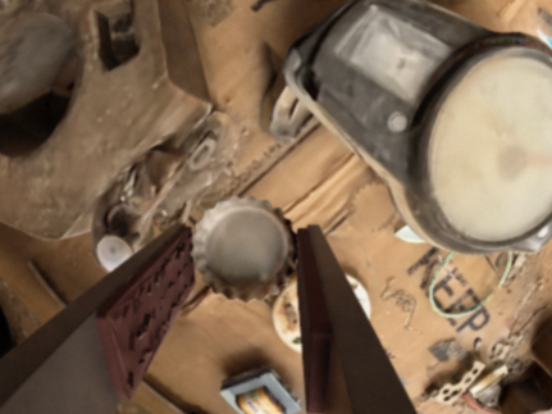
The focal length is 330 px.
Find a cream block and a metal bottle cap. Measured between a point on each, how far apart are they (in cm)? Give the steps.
Cream block: pixel (452, 389), depth ≈ 23.7 cm
Metal bottle cap: pixel (242, 256), depth ≈ 10.0 cm
Gap across the image ≈ 23.7 cm
Depth gap = 23.7 − 10.0 = 13.7 cm
Total distance = √(gap across the image² + depth gap²) = √(23.7² + 13.7²) = 27.4 cm
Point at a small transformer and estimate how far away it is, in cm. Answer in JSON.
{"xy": [267, 408], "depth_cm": 20.4}
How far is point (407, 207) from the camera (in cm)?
16.4
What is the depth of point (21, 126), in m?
0.150
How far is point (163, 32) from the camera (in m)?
0.121
